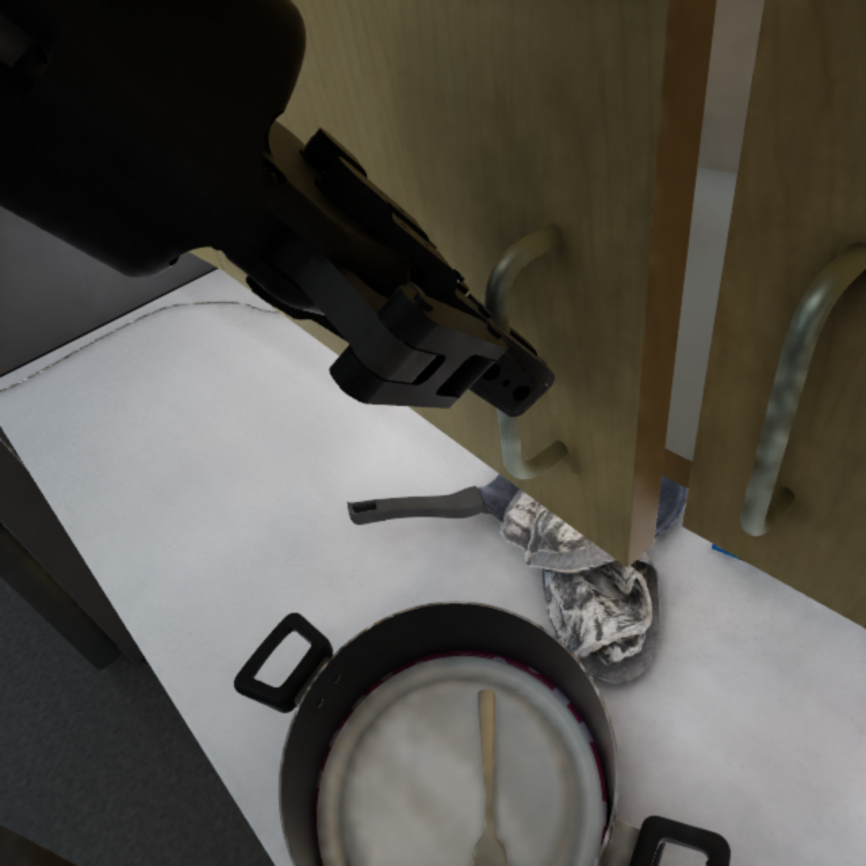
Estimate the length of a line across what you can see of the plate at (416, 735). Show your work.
Actual span ~ 22.1 cm
Edges: (326, 761), (595, 761)
Span in pixels = 595 - 326 = 269 px
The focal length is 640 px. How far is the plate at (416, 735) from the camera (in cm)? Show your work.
Depth = focal length * actual span / span in pixels = 640 * 22.1 / 269 = 52.6 cm
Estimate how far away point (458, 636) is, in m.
0.581
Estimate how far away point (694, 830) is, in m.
0.405
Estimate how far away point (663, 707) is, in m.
0.558
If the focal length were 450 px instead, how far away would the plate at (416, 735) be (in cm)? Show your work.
Depth = focal length * actual span / span in pixels = 450 * 22.1 / 269 = 37.0 cm
